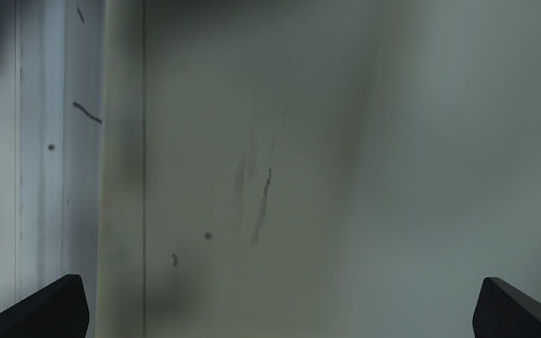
[request] which of the point at <8, 310> and the point at <18, 199> does the camera see from farther away
[reply] The point at <18, 199> is deeper.
[request] Estimate how far from the lens the point at <51, 331> is.
[reply] It's 0.098 metres away.
[request] Estimate, in the real 3D scene, the distance from the point at <47, 301> to the point at <475, 324>.
[reply] The distance is about 0.091 metres.
